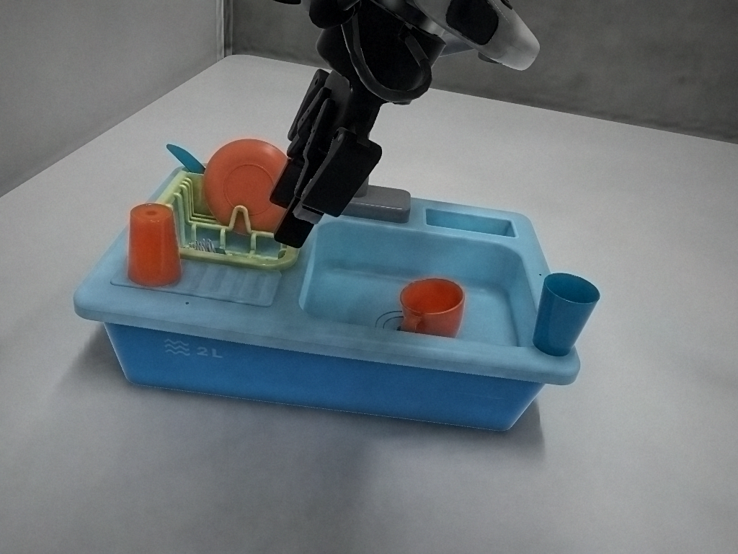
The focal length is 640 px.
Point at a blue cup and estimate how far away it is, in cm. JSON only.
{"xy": [566, 309], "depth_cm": 45.3}
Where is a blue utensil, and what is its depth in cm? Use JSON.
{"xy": [189, 159], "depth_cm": 65.2}
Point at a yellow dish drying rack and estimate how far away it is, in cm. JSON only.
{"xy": [195, 202], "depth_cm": 66.4}
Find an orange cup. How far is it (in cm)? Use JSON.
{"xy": [160, 234], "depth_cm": 46.8}
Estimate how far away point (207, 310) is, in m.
0.473
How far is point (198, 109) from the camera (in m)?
1.109
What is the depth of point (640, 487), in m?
0.516
